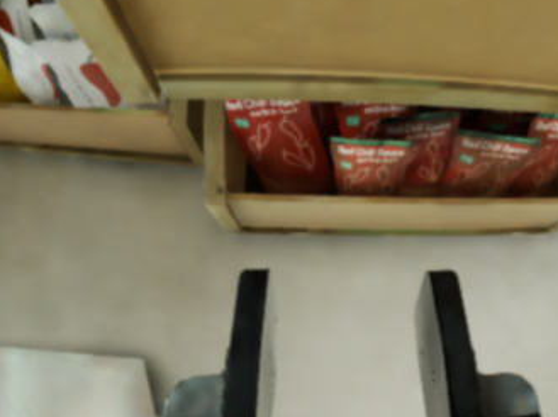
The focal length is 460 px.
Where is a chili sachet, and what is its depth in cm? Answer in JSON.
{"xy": [360, 160], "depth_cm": 15.3}
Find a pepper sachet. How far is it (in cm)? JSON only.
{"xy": [21, 56], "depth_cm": 14.0}
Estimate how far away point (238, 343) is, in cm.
8.5
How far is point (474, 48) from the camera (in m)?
0.071
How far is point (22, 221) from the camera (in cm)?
20.4
